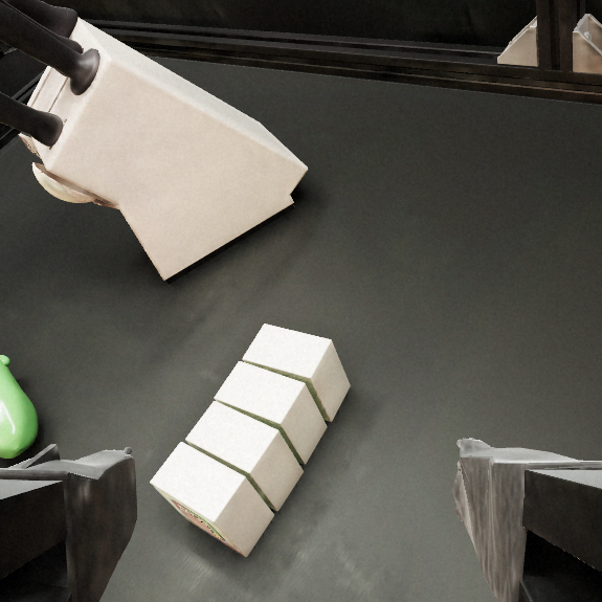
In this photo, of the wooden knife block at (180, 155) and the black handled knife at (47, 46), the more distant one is the wooden knife block.
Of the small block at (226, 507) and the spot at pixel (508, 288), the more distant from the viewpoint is the spot at pixel (508, 288).
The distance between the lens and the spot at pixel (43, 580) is 9.5 centimeters.
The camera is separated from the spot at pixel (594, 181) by 36.6 centimeters.
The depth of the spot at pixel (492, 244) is 35.8 centimeters.
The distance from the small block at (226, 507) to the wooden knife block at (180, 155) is 19.0 centimeters.
